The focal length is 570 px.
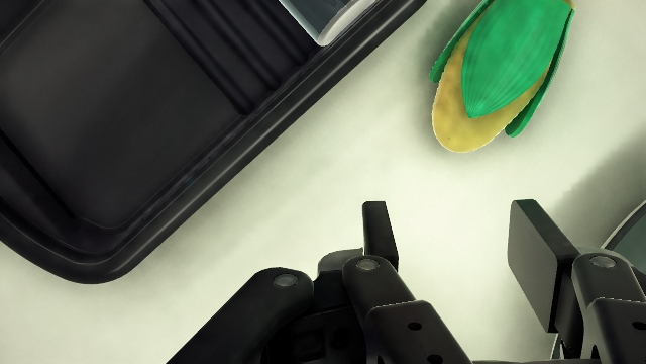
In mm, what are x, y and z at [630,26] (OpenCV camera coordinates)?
(137, -69, 254)

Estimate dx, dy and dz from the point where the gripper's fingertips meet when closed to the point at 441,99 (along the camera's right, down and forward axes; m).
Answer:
(0.013, -0.049, 0.069)

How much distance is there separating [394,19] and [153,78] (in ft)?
0.399

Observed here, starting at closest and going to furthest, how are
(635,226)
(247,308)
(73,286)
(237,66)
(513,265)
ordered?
1. (247,308)
2. (513,265)
3. (635,226)
4. (237,66)
5. (73,286)

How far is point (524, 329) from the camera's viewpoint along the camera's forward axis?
0.271 metres

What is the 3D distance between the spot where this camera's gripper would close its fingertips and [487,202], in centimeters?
10.4

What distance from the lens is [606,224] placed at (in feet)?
0.859

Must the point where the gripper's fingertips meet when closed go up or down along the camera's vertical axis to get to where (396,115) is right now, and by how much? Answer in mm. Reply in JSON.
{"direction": "up", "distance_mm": 45}

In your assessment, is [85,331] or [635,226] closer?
[635,226]

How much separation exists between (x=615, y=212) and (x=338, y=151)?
0.131 m

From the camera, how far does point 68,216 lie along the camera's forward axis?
28.7 centimetres

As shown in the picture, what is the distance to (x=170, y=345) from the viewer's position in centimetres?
29.4

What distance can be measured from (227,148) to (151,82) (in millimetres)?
62

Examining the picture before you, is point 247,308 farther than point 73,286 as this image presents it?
No

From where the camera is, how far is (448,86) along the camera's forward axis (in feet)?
0.779

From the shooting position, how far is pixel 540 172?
26.4 cm

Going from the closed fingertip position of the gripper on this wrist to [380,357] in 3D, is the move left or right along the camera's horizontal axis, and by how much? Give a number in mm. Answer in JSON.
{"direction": "left", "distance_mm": 27}

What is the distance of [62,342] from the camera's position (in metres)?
0.302

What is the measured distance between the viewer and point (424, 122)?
0.268m

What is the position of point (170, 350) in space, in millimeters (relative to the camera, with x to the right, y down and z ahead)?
(-79, 87, 294)

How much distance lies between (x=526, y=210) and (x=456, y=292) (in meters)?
0.125

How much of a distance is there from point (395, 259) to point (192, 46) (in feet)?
0.595

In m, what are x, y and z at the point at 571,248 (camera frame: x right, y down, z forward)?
(0.059, 0.016, 0.135)

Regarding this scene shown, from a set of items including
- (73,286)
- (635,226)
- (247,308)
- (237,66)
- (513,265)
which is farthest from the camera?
(73,286)

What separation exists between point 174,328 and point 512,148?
7.50 inches

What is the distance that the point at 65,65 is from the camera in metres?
0.285
